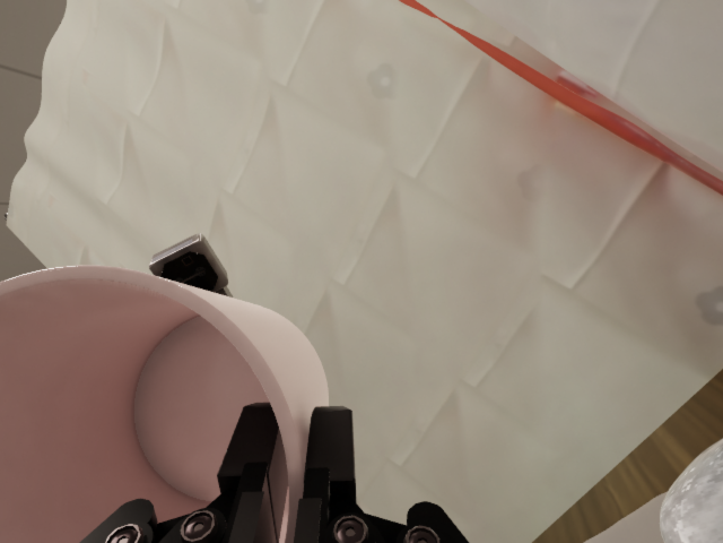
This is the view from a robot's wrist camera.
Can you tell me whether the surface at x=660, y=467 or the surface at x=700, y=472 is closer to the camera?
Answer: The surface at x=700, y=472.
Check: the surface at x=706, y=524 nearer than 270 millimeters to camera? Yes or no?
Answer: Yes.
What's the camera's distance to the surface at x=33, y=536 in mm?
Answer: About 98 millimeters.
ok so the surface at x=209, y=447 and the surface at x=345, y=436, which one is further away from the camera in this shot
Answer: The surface at x=209, y=447.
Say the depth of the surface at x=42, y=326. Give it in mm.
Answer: About 92 millimeters.
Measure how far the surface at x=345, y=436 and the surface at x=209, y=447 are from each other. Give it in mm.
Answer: About 105 millimeters.
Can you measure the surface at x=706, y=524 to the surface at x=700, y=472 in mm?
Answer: About 24 millimeters.
